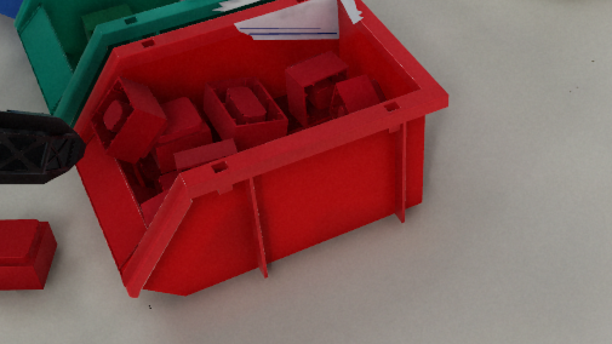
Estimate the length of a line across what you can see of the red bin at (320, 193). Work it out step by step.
Actual span ≈ 19.3 cm
Opposite edges: (86, 193), (443, 89)
Span in the image = sqrt((443 - 86)^2 + (193 - 89)^2) = 372 px
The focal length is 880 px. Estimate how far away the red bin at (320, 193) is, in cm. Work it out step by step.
Depth = focal length * actual span / span in the image = 880 * 19.3 / 372 = 45.7 cm
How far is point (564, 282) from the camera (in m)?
0.457
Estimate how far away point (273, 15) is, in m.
0.490
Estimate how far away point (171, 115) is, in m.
0.478
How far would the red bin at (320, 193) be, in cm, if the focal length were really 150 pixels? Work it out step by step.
Depth = focal length * actual span / span in the image = 150 * 19.3 / 372 = 7.8 cm
